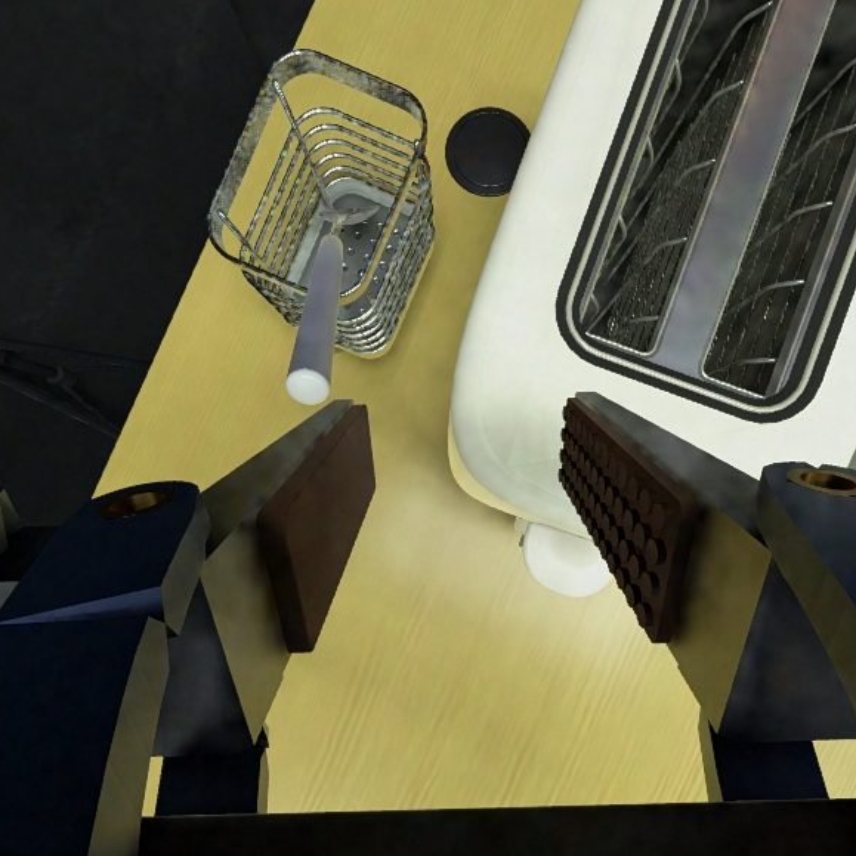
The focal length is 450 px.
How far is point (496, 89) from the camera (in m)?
0.30
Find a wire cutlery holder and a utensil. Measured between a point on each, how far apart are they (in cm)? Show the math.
Wire cutlery holder: at (376, 287), depth ≈ 28.9 cm
Utensil: at (318, 345), depth ≈ 15.4 cm
Difference in the image plane ≈ 8.2 cm
Depth difference = 28.9 - 15.4 = 13.5 cm
Total distance = √(difference in the image plane² + depth difference²) = √(8.2² + 13.5²) = 15.8 cm
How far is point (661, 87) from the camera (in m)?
0.14
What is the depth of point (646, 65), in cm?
13.6
